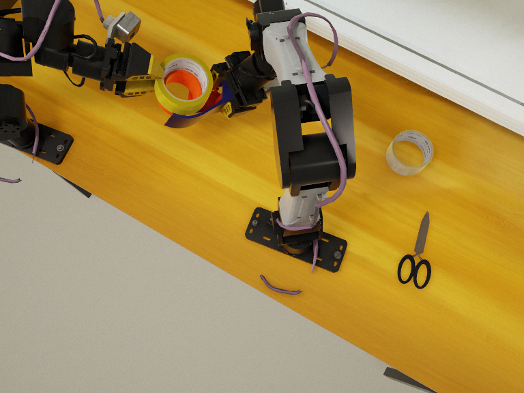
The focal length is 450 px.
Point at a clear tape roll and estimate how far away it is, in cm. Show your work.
Pixel: (391, 157)
Edge pixels: (392, 169), (426, 135)
Apparent size = √((426 - 392)² + (169 - 135)²) = 48 px
True size ≈ 9.6 cm
Distance from the camera = focal length × true size / apparent size = 450 × 9.6 / 48 = 90.0 cm
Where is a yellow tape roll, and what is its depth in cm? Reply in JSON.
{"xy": [175, 62], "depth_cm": 80.6}
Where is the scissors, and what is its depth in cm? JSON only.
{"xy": [424, 227], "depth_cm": 92.2}
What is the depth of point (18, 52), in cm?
70.4
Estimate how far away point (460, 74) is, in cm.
178.6
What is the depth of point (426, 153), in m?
0.956
